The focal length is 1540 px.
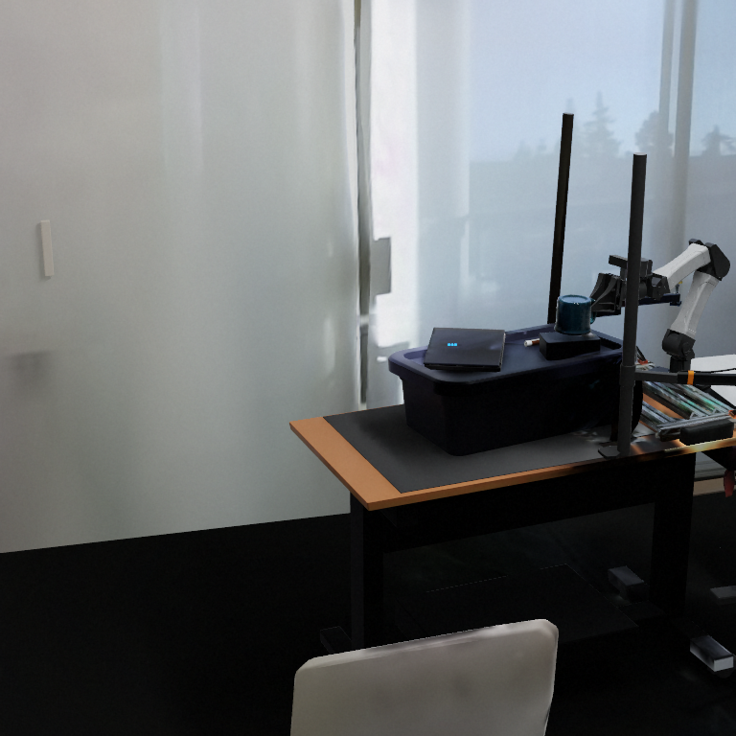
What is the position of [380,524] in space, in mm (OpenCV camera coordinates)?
(36, 437, 4301)

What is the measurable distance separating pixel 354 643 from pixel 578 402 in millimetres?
961

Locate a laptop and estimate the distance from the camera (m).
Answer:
(476, 342), 4.426 m

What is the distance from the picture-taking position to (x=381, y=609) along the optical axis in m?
4.394

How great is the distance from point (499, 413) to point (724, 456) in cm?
69.0

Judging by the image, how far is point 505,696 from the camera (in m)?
2.810

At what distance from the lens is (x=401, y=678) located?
2744mm

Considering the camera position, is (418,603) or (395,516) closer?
(395,516)

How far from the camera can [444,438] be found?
423.4 cm

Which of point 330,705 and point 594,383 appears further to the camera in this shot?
point 594,383

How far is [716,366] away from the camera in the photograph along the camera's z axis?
5090mm

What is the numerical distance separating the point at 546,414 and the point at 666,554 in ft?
2.509

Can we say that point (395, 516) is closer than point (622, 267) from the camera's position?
Yes

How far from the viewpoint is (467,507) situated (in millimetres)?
4384

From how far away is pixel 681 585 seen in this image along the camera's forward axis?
4.787 m

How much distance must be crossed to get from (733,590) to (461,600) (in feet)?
3.383

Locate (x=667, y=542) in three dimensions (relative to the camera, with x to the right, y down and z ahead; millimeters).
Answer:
(923, 539, 4750)

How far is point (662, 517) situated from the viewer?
15.594 ft
